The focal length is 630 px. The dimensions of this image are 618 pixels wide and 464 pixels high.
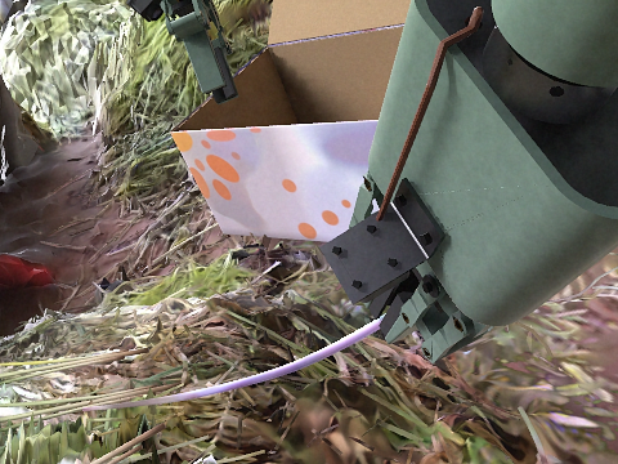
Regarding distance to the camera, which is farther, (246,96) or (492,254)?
(246,96)

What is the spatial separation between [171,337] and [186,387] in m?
0.097

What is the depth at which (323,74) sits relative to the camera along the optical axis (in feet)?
4.090

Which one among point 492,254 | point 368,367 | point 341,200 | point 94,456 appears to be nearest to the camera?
point 492,254

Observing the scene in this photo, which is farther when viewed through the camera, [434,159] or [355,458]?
[355,458]

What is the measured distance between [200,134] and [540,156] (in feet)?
3.004

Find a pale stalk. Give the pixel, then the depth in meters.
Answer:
(372, 328), 0.365 meters

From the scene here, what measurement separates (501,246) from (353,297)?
6.6 centimetres

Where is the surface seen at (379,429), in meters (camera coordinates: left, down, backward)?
(-0.067, 0.189, -0.606)

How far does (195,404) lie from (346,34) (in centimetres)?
78.9

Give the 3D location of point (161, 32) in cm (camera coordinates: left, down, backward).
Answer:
(39.4, -53.1, -168.2)

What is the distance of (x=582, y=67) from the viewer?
15.0cm

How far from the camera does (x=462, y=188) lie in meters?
0.207

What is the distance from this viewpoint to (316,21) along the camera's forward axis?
1.208m

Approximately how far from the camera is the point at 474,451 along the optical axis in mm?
529

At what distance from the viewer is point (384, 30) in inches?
44.06

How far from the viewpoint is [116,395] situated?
0.612m

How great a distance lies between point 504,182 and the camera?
18.5cm
